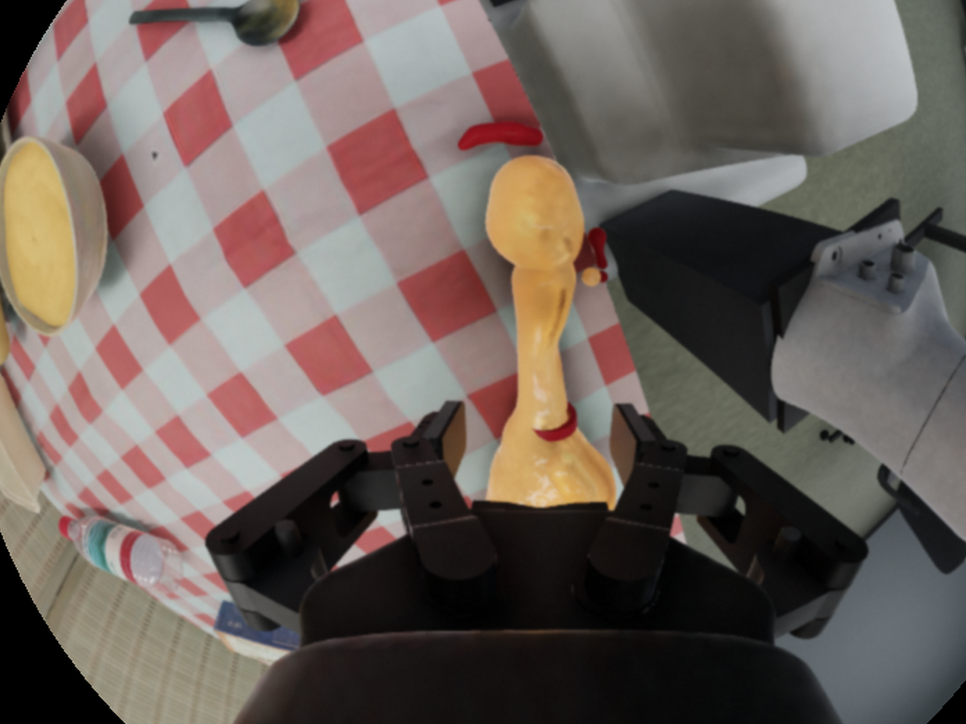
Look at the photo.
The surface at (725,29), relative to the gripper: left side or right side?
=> Right.
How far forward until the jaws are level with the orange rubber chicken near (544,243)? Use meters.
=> 0.023 meters.
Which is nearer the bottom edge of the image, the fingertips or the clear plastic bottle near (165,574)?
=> The clear plastic bottle near (165,574).
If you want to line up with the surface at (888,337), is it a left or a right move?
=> Right.
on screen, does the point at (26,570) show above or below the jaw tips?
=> Below.
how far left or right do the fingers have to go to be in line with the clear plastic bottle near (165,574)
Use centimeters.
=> Left 36.5 centimeters.
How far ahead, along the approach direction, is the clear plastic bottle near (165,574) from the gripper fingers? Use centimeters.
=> 1.5 centimeters.
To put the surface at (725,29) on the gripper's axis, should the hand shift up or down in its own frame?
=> Up.
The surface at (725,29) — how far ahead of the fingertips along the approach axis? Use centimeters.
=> 9.2 centimeters.
